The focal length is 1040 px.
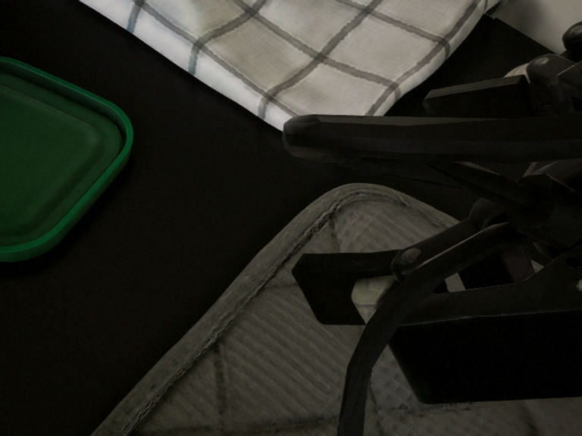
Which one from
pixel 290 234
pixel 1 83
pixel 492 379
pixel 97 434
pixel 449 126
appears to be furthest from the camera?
pixel 1 83

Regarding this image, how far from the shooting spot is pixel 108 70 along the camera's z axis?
0.45 meters

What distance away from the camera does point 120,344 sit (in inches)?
14.43

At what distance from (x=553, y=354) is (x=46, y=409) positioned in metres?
0.18

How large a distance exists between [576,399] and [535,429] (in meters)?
0.02

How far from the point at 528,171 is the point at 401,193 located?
13.2cm

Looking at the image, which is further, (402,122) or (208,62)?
(208,62)

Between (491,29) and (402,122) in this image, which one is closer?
(402,122)

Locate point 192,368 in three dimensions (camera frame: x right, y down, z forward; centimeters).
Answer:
(-3.3, 5.1, 35.2)

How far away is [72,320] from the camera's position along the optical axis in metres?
0.37

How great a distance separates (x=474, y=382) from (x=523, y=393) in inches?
0.46

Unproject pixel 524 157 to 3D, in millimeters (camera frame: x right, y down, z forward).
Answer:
(27, -7, 119)

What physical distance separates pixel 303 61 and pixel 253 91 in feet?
0.10

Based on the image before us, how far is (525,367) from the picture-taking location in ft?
0.79

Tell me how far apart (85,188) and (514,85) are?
0.554 feet

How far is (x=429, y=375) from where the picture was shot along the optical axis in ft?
0.83

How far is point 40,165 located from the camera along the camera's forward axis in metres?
0.41

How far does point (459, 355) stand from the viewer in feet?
0.81

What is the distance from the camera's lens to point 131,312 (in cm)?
37.6

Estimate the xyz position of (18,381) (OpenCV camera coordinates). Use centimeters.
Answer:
(-9.2, 5.6, 35.3)

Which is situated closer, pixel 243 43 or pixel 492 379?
pixel 492 379

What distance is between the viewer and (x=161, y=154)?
0.42 meters

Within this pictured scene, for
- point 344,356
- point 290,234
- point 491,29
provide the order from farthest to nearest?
1. point 491,29
2. point 290,234
3. point 344,356
